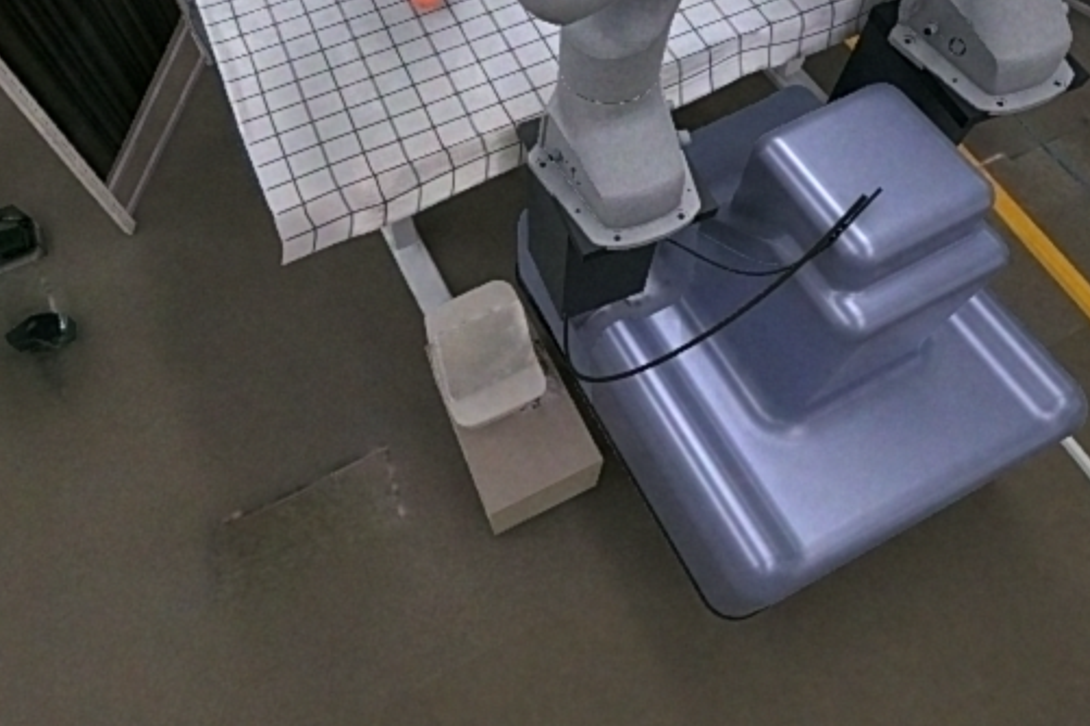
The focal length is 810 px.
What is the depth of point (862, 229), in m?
0.899
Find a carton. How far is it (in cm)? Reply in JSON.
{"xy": [516, 472], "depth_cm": 136.1}
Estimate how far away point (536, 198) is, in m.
1.139
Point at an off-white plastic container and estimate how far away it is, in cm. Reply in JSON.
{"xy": [475, 385], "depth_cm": 129.4}
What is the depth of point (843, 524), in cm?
111.2
